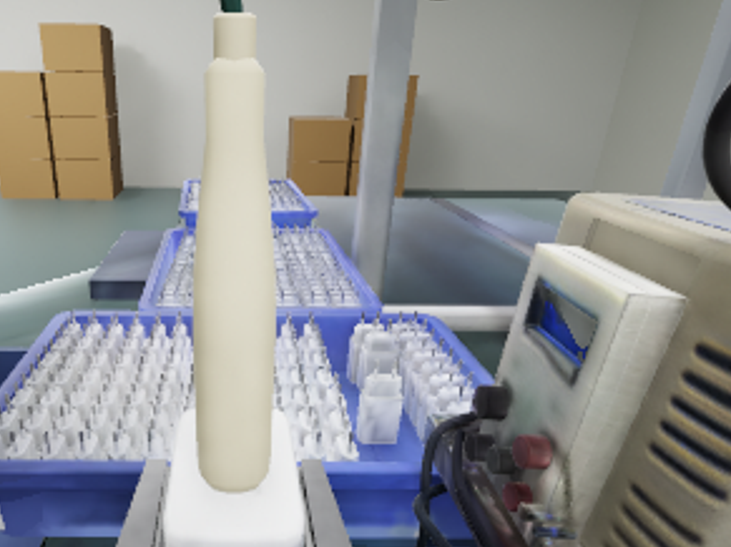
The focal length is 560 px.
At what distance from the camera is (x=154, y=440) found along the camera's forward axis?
0.416 metres

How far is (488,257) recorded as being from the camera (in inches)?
53.63

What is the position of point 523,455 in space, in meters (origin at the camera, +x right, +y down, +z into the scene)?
(0.067, 0.087, 0.271)

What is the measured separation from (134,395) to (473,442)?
0.304m

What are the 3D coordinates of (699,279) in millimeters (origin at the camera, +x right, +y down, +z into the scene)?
(115, 6, 242)

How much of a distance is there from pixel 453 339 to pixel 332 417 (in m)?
0.233

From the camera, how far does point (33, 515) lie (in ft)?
1.247

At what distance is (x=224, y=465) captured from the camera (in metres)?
0.089

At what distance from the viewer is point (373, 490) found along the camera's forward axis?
440 mm

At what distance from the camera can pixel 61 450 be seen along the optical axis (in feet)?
1.280

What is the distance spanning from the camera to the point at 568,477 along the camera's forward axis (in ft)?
0.858

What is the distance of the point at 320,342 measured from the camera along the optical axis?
1.969 feet
